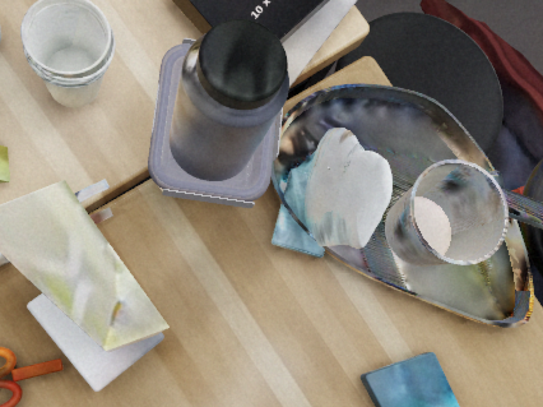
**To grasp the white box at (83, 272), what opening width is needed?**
Somewhere near 60 mm.

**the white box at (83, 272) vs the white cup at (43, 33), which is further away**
It would be the white cup.

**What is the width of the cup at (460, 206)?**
Around 132 mm across.

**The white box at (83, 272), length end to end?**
That's around 136 mm.

